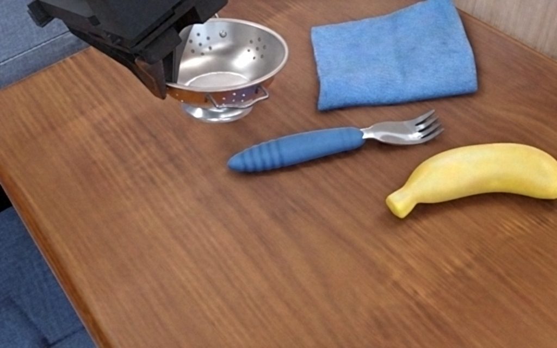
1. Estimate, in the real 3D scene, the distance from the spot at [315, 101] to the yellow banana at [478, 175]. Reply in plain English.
About 15.4 cm, straight-line.
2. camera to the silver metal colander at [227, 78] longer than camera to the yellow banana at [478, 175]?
Yep.
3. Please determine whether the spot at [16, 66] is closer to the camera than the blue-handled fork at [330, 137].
Nope.
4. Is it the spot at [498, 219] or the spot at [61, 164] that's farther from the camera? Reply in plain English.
My answer is the spot at [61, 164].
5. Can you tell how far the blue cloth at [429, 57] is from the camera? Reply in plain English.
Looks like 61.5 cm.
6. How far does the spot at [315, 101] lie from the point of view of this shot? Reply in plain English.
Depth: 60.9 cm.
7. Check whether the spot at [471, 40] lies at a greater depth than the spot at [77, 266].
Yep.
